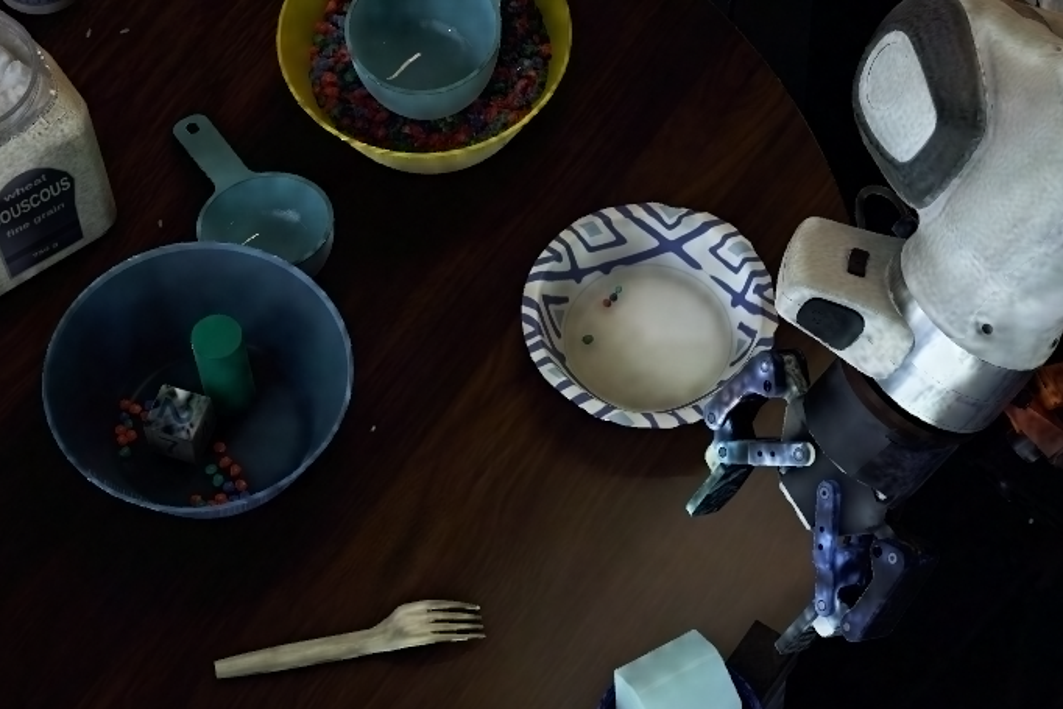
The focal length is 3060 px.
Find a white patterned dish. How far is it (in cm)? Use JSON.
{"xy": [641, 359], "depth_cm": 179.4}
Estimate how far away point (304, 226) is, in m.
1.82
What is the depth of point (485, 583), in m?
1.73
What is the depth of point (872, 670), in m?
2.82
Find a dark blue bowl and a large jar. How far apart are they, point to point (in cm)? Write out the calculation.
Dark blue bowl: at (158, 303), depth ≈ 176.8 cm
Large jar: at (35, 200), depth ≈ 175.2 cm
Offset in the image plane ≈ 8.9 cm
Depth offset = 176.8 − 175.2 = 1.6 cm
Straight-line distance = √(offset in the image plane² + depth offset²) = √(8.9² + 1.6²) = 9.0 cm
